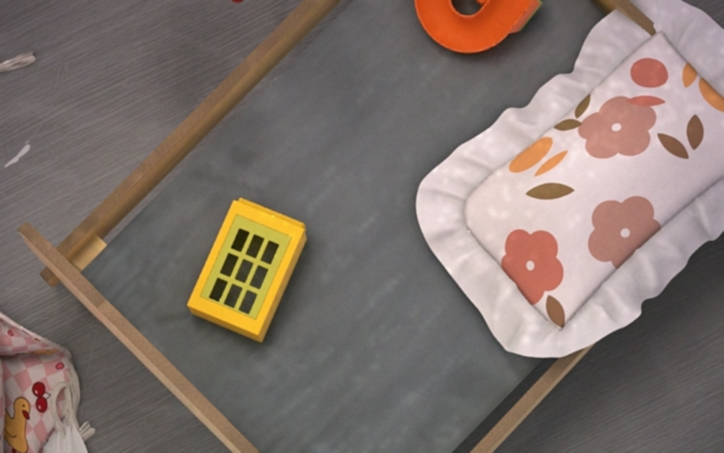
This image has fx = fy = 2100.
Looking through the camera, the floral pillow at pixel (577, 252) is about 1.68 m away.
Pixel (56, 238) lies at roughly 1.83 m from the camera.
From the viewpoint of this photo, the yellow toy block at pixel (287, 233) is 1.71 m away.
